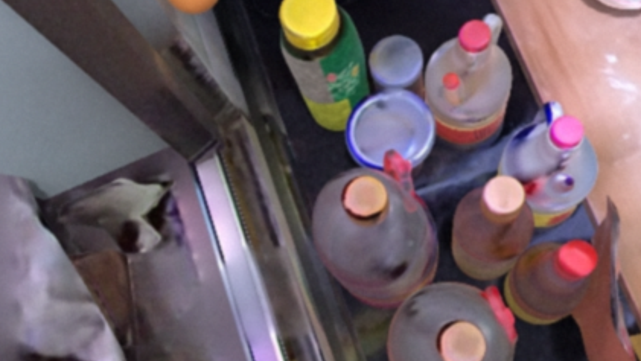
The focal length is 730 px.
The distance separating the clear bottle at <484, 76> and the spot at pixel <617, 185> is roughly 0.21 meters.
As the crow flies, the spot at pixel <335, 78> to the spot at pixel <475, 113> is 0.14 meters.
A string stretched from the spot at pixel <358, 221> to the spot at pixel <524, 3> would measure 0.43 meters.
